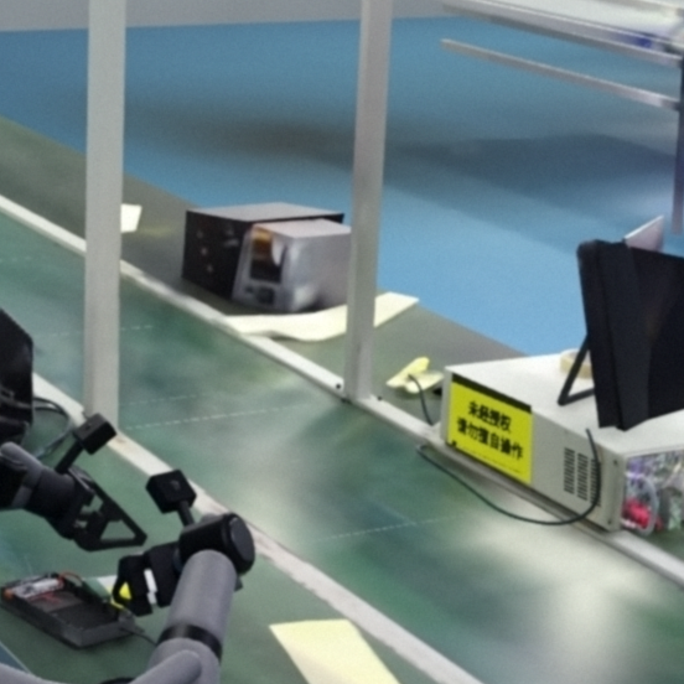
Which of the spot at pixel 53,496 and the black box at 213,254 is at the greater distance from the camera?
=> The black box at 213,254 sits farther back.
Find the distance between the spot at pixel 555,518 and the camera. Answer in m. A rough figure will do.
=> That's 3.0 meters.
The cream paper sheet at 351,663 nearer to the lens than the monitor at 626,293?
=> Yes
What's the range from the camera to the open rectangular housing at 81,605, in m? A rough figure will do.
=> Depth: 2.6 meters.
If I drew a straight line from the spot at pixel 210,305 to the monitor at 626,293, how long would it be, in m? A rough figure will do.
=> ~1.2 meters
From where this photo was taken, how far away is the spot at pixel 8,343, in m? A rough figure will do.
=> Approximately 3.1 meters.
